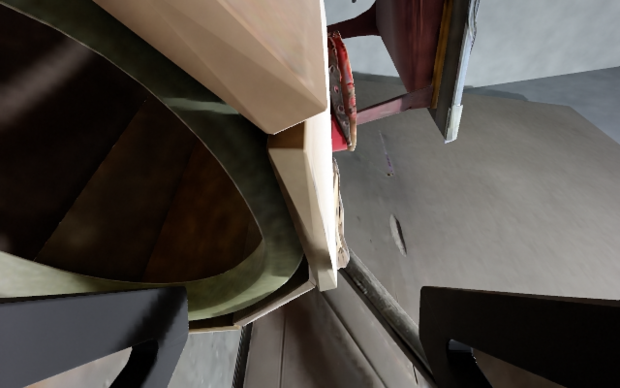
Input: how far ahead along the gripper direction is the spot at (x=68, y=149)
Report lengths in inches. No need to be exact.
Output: 4 in.
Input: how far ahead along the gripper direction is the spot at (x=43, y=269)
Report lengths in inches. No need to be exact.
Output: 2 in.
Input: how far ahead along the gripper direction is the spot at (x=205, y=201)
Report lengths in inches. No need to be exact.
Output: 4 in.
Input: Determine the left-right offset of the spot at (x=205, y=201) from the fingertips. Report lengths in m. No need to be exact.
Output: Left by 0.06 m.
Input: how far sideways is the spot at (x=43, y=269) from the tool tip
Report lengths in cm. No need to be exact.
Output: Left by 12 cm.
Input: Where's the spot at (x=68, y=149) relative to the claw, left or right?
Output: Left.
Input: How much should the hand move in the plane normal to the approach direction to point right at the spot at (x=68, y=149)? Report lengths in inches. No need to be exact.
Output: Left by 6 in; up by 2 in.
